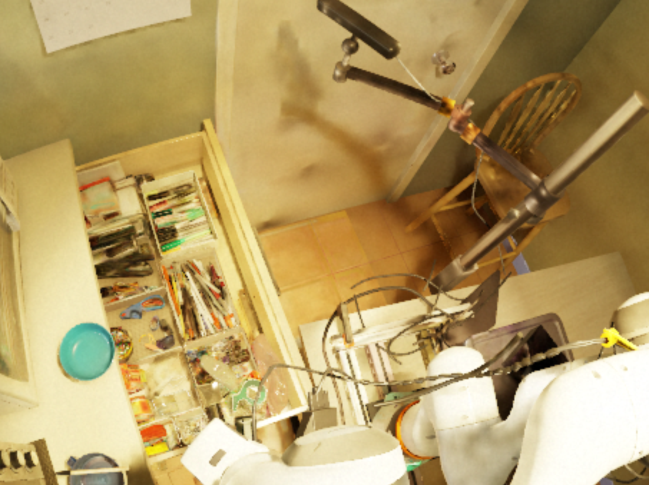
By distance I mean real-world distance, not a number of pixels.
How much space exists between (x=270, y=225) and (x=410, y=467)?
4.330ft

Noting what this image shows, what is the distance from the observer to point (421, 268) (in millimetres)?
2136

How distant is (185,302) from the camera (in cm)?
106.4

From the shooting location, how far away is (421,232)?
2225 mm

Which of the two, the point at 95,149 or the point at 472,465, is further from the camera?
the point at 95,149

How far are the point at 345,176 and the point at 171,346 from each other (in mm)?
1116

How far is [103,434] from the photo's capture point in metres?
0.747

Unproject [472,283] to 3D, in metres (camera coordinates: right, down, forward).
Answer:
(0.726, 0.191, 2.161)

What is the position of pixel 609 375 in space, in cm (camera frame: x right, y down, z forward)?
(26.3, 11.2, 34.9)

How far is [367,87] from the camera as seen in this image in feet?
4.555

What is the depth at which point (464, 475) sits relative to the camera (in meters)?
0.605

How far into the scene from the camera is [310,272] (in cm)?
200.4

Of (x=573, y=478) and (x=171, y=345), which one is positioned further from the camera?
(x=171, y=345)

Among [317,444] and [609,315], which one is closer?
[317,444]

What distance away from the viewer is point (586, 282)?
1328 millimetres

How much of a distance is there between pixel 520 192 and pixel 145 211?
130.0cm

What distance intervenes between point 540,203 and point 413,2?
0.662 meters

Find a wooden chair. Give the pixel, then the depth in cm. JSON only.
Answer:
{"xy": [532, 158], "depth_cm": 171.3}
